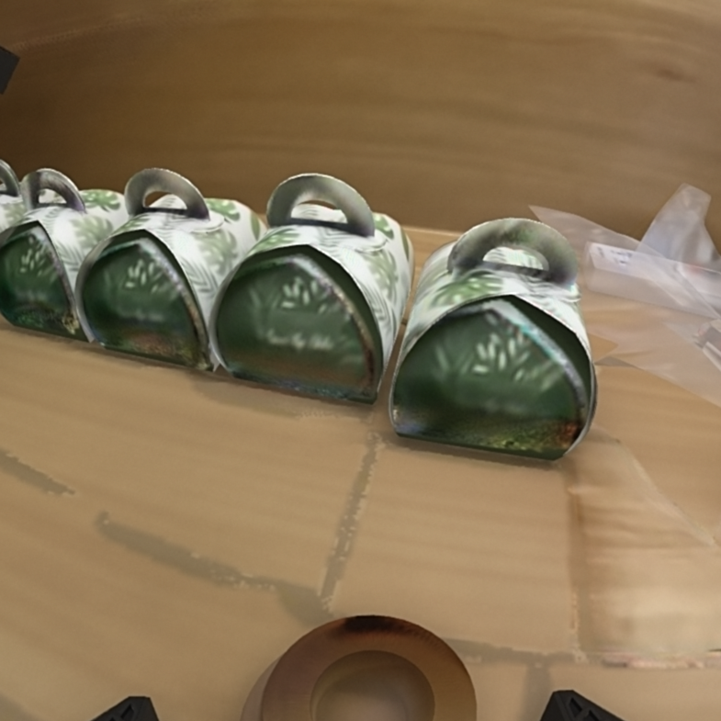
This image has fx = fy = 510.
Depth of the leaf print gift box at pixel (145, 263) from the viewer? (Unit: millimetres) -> Roughly 197 mm from the viewpoint.
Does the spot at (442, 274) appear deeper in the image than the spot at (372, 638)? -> yes
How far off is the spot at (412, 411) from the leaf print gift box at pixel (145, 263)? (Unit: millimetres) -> They're about 124 mm apart.
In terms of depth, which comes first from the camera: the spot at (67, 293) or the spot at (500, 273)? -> The spot at (500, 273) is closer.
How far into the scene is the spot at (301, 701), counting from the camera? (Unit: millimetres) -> Depth: 76 mm.
